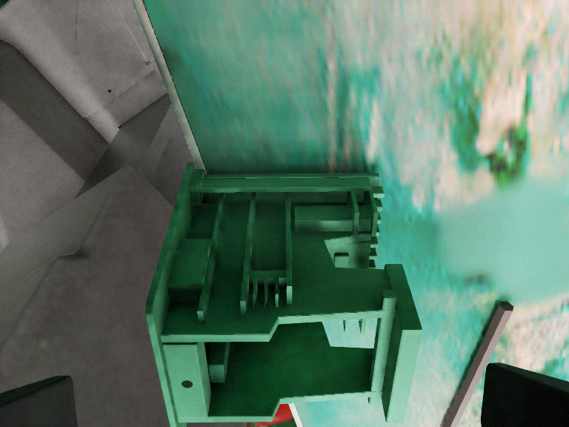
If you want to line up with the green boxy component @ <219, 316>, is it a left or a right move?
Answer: For the green boxy component @ <219, 316>, it's left.
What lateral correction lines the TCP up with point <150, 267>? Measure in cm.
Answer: About 9.3 centimetres to the left.
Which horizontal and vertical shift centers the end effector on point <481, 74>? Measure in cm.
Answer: Shift it 5.4 centimetres to the right and 6.4 centimetres up.
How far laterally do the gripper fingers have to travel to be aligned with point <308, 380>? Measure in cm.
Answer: I'd say 0.8 centimetres to the right.
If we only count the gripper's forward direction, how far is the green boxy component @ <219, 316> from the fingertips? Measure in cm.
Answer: 1.4 centimetres along the approach axis.
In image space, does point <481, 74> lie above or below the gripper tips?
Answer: Point <481, 74> appears above the gripper tips in the photo.
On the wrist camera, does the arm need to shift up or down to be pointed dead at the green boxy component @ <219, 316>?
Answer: Move up in the image.
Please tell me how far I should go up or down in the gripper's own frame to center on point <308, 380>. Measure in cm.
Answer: The up/down move of the end effector in its own frame that lines it up with point <308, 380> is 1.4 centimetres down.
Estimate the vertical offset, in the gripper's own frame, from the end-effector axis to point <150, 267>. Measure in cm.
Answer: The TCP, moving up or down in the end effector's frame to center on point <150, 267>, needs to go 6.1 centimetres down.
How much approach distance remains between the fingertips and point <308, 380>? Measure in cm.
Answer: Point <308, 380> is 2.8 centimetres ahead.
